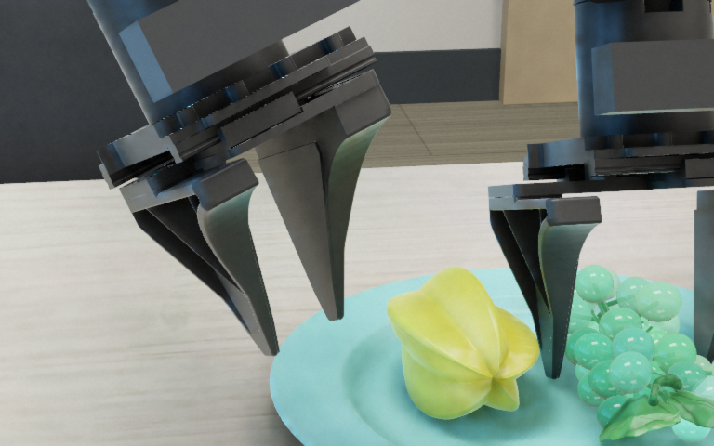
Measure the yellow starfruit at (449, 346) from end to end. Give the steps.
Actual size ~ 5.7 cm
Opposite edges: (401, 359), (528, 326)
Apparent size = sqrt((528 - 401)**2 + (359 - 326)**2) = 131 px
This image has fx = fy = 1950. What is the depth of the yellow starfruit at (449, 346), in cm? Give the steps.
Depth = focal length * actual size / apparent size = 1950 * 5.7 / 131 = 84.8 cm
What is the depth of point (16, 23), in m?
1.137
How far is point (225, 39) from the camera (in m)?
0.611
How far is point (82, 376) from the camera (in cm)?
86.2
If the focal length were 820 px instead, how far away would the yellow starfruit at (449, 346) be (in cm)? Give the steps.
Depth = focal length * actual size / apparent size = 820 * 5.7 / 131 = 35.7 cm
